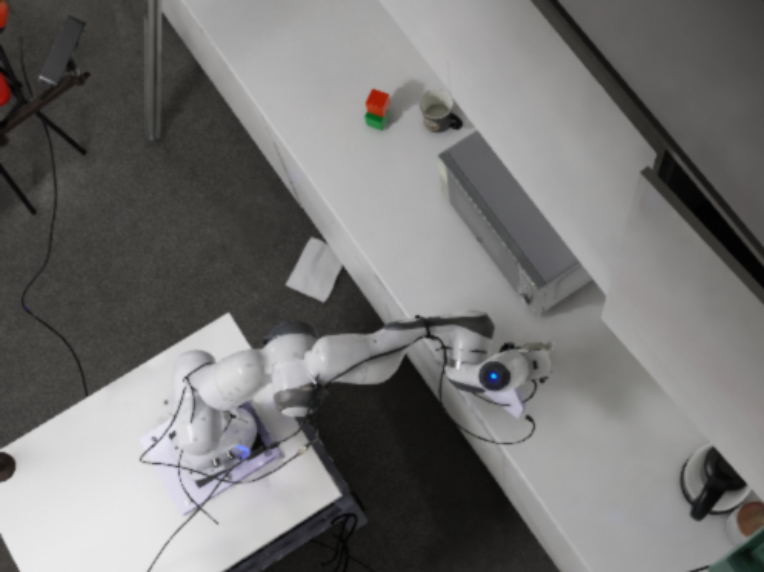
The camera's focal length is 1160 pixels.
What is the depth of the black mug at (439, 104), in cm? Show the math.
True span ≈ 11.6 cm
Edges: (438, 89), (442, 132)
Span in the image = √((442 - 438)² + (132 - 89)²) = 43 px
Depth = focal length · true span / span in the image = 1160 · 11.6 / 43 = 312.9 cm
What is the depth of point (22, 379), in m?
3.926
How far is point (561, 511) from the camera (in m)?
2.881
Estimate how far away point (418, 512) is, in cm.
377.3
